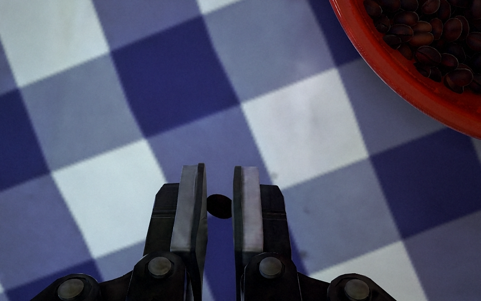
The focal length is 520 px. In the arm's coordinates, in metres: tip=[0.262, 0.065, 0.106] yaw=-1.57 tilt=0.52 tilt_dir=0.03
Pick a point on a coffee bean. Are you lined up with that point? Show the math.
Coffee bean: at (453, 29)
Spot straight below the gripper: (229, 163)
Offset right in the picture ≈ 0.086 m
Offset up in the picture ≈ 0.054 m
Picture right, in the arm's axes = (cos(yaw), sin(yaw)) = (cos(-1.57), sin(-1.57)) = (0.001, -1.000)
Picture up, in the arm's axes = (-sin(yaw), cos(yaw)) = (1.000, 0.001)
Move = offset right · picture right + offset up · picture up = 0.086 · (0.001, -1.000) + 0.054 · (1.000, 0.001) = (0.054, -0.086) m
Target = tip + move = (0.262, 0.065) + (0.054, -0.086) = (0.316, -0.021) m
Length of the move = √(0.054² + (-0.086)²) = 0.102 m
Lined up (within 0.02 m)? 0.102 ≥ 0.02, so no
